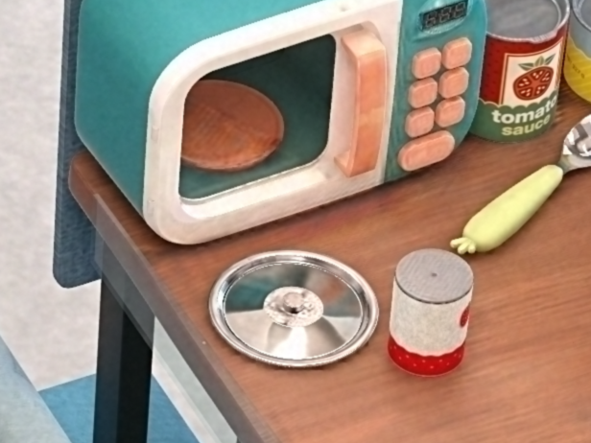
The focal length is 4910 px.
[request] Could you figure out which of the silver lid seen at (317,288) and the spot at pixel (50,130) is farther away?
[reply] spot at pixel (50,130)
[request] Need depth of the teal toy microwave seen at (227,91) from the camera. (Unit: meters) Digits only.
[reply] 2.82
[request] From this vantage point, how far off is the spot at pixel (289,197) in meters? Digits only.
[reply] 2.89
[request] Length of the straight line joining the teal toy microwave seen at (227,91) and the silver lid seen at (317,288) in meters? Digits only.
[reply] 0.13
[request] What's the depth of the spot at pixel (354,236) in this frame in meters? Digits only.
[reply] 2.89
[request] distance from camera to the spot at pixel (244,208) in meters? Digits only.
[reply] 2.87
